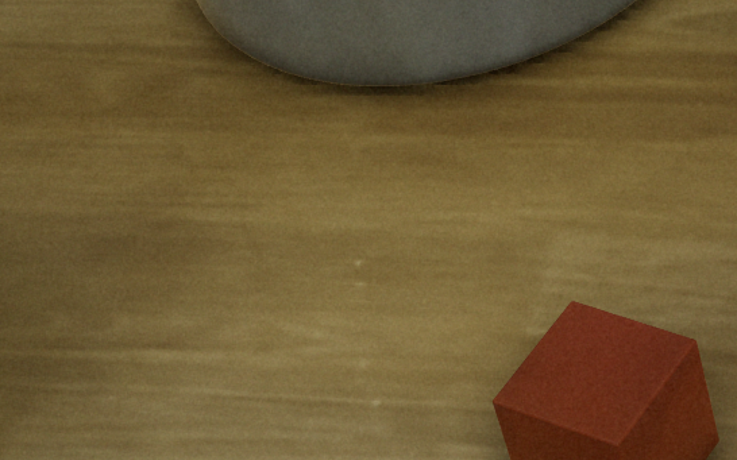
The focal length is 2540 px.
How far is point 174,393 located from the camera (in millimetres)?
479

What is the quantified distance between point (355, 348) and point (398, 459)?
0.031m

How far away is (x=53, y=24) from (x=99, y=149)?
1.96 inches

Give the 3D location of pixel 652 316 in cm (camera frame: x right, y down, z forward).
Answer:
(5.2, 1.6, 46.3)

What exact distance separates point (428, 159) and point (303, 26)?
0.128 feet

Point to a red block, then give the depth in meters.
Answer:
[643, 383], 0.415 meters

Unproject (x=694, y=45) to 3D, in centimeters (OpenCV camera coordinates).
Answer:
(6.6, -3.8, 51.6)

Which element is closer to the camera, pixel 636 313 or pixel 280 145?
pixel 636 313

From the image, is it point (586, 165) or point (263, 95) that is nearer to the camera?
point (586, 165)

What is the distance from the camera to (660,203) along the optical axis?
48.5cm

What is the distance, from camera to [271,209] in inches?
20.13

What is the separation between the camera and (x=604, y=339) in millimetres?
425

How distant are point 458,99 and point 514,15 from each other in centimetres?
2.2

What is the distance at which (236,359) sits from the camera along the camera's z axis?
18.98 inches

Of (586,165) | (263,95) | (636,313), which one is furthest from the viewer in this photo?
(263,95)

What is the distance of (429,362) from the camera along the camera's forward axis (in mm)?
469

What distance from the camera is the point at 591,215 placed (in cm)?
48.7

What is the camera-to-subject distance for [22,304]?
0.509 metres
